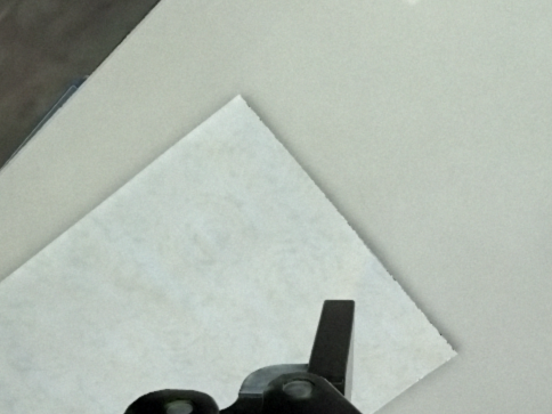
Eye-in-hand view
Distance, the surface at x=265, y=407 to the surface at x=67, y=195? Reply in plain English.
Answer:
It's about 249 millimetres.
distance the surface at x=494, y=169 and the surface at x=167, y=134
Reply in plain English.
Answer:
It's about 162 millimetres.
Estimate how far from the lens the surface at x=67, y=195 is. Reply in plain English.
Answer:
Roughly 337 millimetres.
Does the surface at x=494, y=169 sit beyond the 200 millimetres mark from the camera?
Answer:
Yes
camera distance: the surface at x=265, y=407 less than the surface at x=140, y=83?
Answer:
Yes
Please tell me the depth of the surface at x=208, y=116 as seen from the camera. Reply in plain English.
Answer:
About 321 millimetres.
